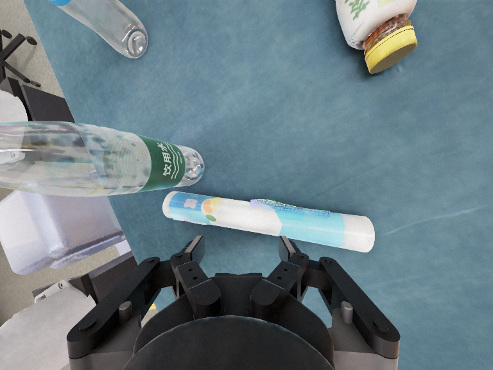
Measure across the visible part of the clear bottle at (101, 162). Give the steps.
Physical size ≈ 5.9 cm
Edges: (100, 195), (103, 126)
Apparent size = sqrt((103 - 100)^2 + (195 - 126)^2) = 69 px
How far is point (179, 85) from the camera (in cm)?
26.8
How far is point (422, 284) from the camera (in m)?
0.208
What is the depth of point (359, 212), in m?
0.219
